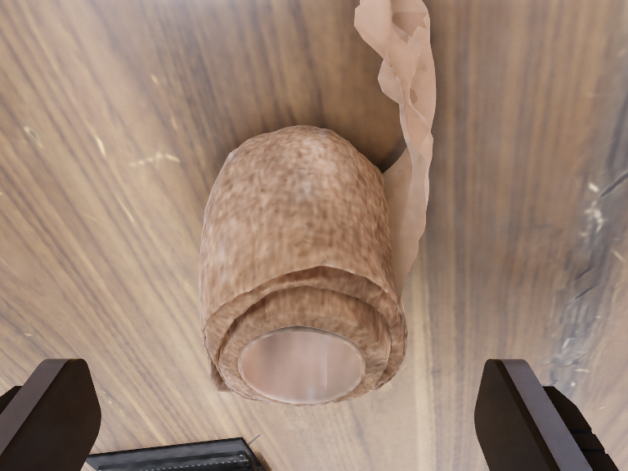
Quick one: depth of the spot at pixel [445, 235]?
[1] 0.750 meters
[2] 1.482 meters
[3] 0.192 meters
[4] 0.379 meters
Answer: 3
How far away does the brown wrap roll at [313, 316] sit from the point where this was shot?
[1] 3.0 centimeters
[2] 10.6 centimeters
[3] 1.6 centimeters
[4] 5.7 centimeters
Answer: 2
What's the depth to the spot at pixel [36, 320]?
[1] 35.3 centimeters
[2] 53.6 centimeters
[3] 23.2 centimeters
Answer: 3
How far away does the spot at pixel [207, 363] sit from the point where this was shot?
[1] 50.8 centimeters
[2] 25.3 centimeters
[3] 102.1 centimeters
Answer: 2
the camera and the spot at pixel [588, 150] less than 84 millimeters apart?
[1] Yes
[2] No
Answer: 2
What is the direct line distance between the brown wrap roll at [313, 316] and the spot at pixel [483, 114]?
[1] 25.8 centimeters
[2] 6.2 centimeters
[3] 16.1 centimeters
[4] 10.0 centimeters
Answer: 4
